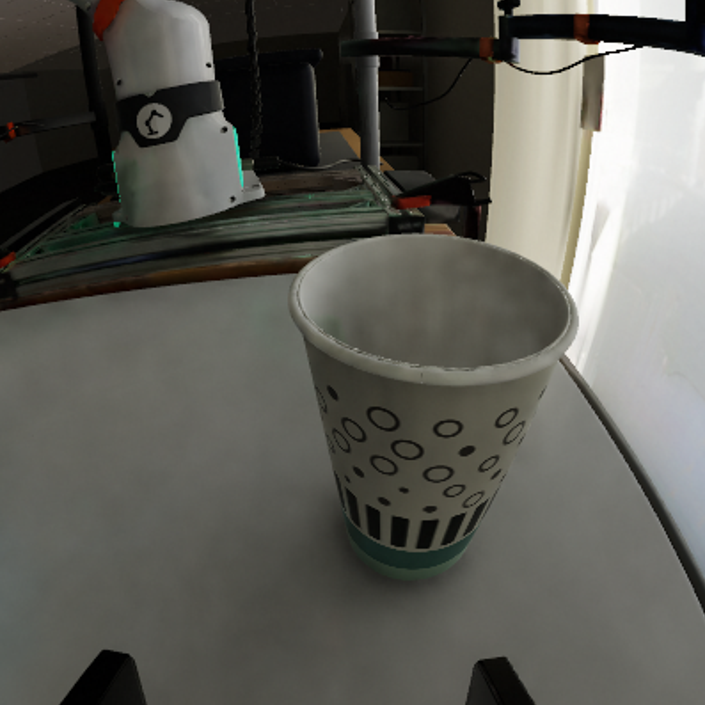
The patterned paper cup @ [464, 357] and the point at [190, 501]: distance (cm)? 14.5cm
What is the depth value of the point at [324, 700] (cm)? 12.0cm
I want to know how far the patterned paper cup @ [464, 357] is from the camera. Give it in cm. 17.0cm
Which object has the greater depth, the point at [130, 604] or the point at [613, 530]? The point at [613, 530]
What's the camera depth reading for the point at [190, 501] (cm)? 19.6cm
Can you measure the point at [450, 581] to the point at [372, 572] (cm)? 3.3cm
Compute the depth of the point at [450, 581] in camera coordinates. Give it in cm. 16.1cm
